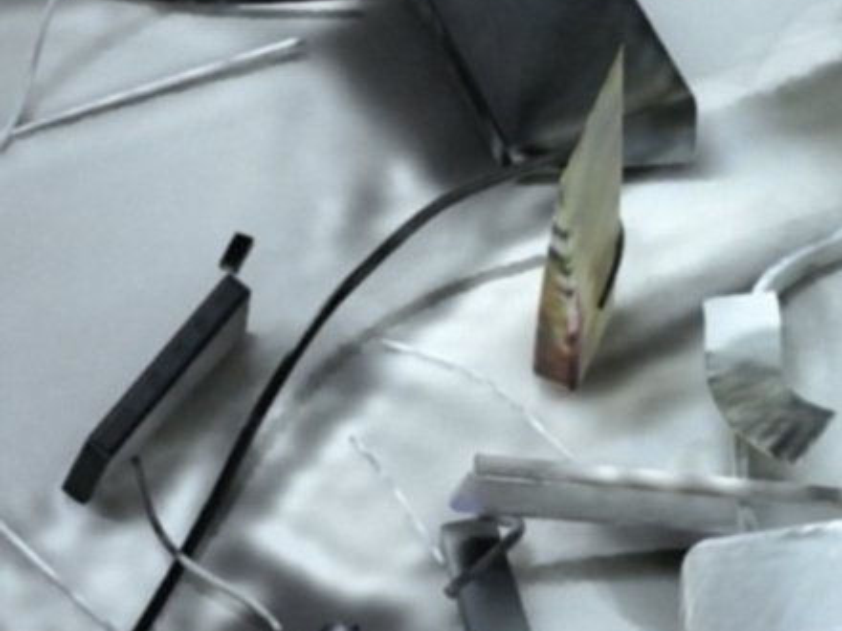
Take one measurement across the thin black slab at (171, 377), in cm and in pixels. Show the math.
Physical size ≈ 11.2 cm
Endpoints: (71, 496), (248, 288)
Size in pixels = √((248 − 71)² + (496 − 288)²) = 273 px
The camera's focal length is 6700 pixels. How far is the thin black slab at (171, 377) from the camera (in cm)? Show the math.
Distance = focal length × physical size ÷ size in pixels = 6700 × 11.2 ÷ 273 = 274.9 cm
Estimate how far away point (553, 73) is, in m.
2.840
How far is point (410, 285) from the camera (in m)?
2.807
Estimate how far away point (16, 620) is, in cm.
270.1
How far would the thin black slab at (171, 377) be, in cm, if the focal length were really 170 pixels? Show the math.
Distance = focal length × physical size ÷ size in pixels = 170 × 11.2 ÷ 273 = 7.0 cm
